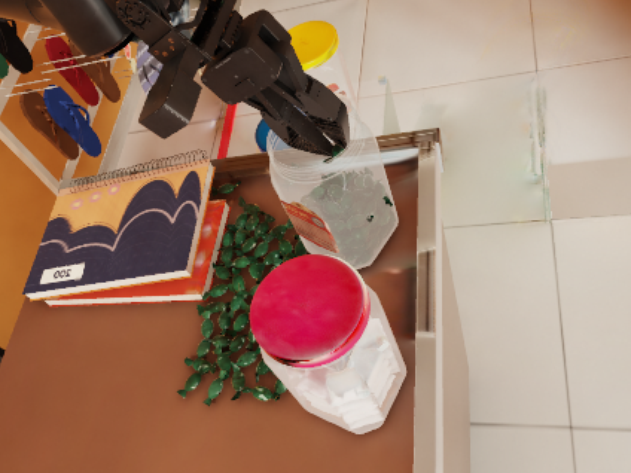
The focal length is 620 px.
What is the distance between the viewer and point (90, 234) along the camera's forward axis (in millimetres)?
933

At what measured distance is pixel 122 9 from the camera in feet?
1.771

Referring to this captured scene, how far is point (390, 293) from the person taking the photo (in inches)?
30.85

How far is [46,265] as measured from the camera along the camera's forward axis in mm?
921

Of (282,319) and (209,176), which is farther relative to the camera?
(209,176)

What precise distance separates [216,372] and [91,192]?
0.395m

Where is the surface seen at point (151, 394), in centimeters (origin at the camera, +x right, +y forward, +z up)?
(-21.7, 79.3, -20.9)

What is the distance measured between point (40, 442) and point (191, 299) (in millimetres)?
280

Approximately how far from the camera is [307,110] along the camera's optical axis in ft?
2.136

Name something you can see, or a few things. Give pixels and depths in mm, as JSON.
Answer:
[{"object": "red ledger", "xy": [220, 207], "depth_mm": 918}, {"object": "clear jar", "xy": [360, 409], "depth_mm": 627}, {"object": "spiral notebook", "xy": [148, 237], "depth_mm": 895}, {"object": "red jar lid", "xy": [289, 329], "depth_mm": 559}]

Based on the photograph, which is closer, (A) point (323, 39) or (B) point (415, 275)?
(B) point (415, 275)

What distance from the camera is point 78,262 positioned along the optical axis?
906 mm

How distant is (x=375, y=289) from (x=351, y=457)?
215 millimetres

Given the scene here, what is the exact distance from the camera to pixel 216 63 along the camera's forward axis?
23.91 inches

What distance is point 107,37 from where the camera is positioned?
605 millimetres

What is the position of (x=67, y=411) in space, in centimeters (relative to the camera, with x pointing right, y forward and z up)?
(-34.0, 81.4, -24.0)

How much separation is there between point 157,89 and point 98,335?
459 millimetres
